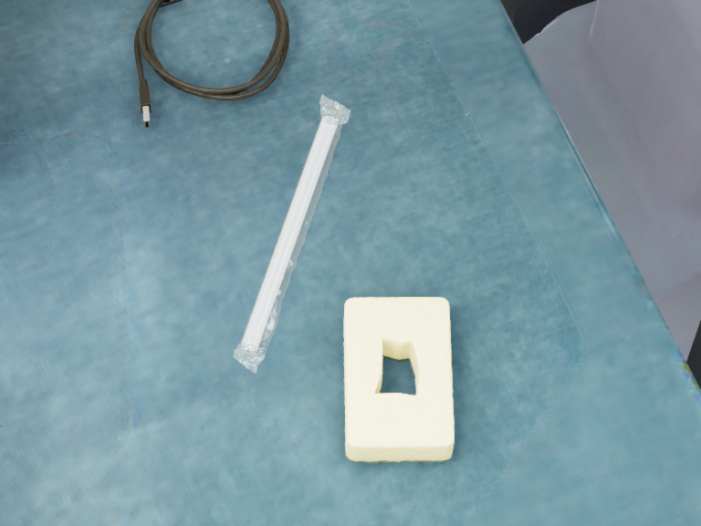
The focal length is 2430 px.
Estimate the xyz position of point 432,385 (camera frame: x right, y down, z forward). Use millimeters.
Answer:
(54, 81, 1597)

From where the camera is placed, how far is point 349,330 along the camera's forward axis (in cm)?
161.5

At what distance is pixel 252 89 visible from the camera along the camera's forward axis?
1723 mm

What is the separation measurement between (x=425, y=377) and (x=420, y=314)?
0.05 meters

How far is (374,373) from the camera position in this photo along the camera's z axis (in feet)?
5.25

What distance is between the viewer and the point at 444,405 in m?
1.59

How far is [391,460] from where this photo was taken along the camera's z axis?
1.60 metres

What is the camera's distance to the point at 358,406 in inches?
62.56

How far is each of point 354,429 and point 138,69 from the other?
0.33 m

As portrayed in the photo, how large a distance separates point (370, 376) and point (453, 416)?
6.1cm

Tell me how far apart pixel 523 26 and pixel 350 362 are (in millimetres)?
607

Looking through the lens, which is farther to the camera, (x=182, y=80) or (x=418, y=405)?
(x=182, y=80)

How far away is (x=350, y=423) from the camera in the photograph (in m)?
1.58

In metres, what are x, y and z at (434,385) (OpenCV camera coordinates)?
(0.056, 0.081, 1.597)

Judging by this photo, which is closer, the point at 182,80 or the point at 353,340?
the point at 353,340

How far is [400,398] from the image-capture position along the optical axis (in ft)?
5.22

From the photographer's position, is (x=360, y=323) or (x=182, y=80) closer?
(x=360, y=323)
